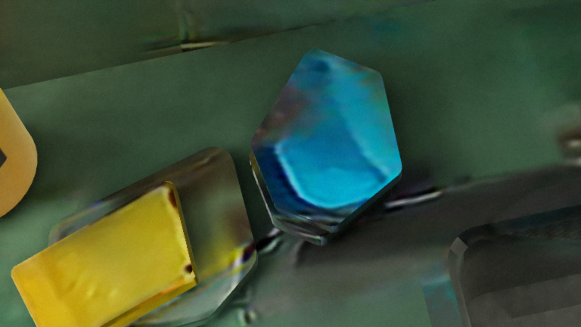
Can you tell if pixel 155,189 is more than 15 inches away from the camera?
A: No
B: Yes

B

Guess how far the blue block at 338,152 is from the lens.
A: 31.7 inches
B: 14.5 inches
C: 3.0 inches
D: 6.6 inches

A

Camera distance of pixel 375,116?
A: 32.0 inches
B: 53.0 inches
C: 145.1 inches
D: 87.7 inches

A

